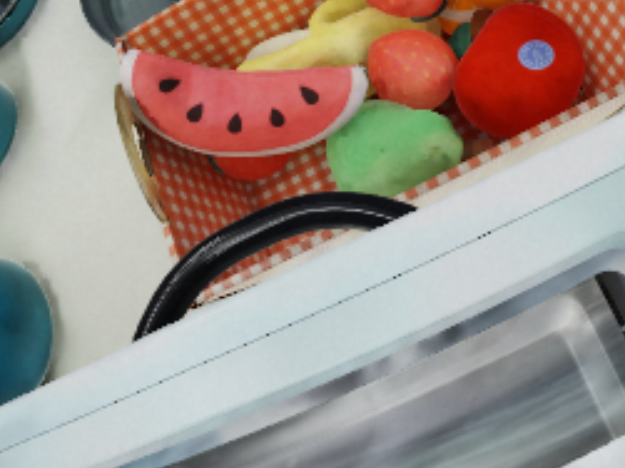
Prompt: Could you estimate how far point <596, 130> is from the camera? Report lengths in inches.
Response: 5.9 in.

Prompt: How far is the plush fruit toy near <504, 51> from me, looking through this camera? Report lengths in inches.
Response: 11.4 in.

Prompt: What's the range from the camera to point <314, 270>? Report lengths in inches.
Response: 6.4 in.

Prompt: The watermelon toy near <163, 95> vs the teal kettle near <1, 297>: is the first one farther from the camera? True or false?
Response: False.

Prompt: What's the straight distance from the teal kettle near <1, 297> over to the watermelon toy near <163, 95>? Report lengths in inches.
Response: 7.8 in.

Prompt: Using depth, how far is the plush fruit toy near <504, 51> from point <412, 280>? Report lengths in inches.
Response: 7.3 in.

Prompt: Say whether point <384, 13> is located less than 6 in from the camera that shot this. True or false?
Response: False.

Prompt: Which of point <474, 85> and point <412, 280> is at the front, depth-wise?
Response: Point <412, 280>.

